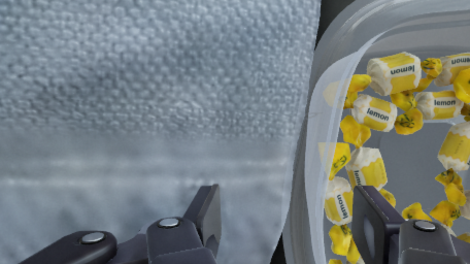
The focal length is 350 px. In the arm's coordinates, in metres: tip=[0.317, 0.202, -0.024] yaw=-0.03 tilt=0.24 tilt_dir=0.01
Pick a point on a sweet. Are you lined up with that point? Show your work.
Sweet: at (363, 111)
Going straight down, the gripper lands at: (265, 181)
Gap right in the picture ≈ 0.047 m
Gap up in the picture ≈ 0.033 m
Picture right, in the arm's axes = (cos(yaw), sin(yaw)) = (cos(-0.03), sin(-0.03)) = (1.000, -0.030)
Picture up, in the arm's axes = (-sin(yaw), cos(yaw)) = (0.030, 1.000)
Move = gap right × picture right + gap up × picture up = 0.047 × (1.000, -0.030) + 0.033 × (0.030, 1.000) = (0.048, 0.032) m
New position = tip + move = (0.317, 0.202) + (0.048, 0.032) = (0.365, 0.234) m
Distance to move = √(0.048² + 0.032²) = 0.058 m
Lined up (within 0.02 m)? 0.058 ≥ 0.02, so no
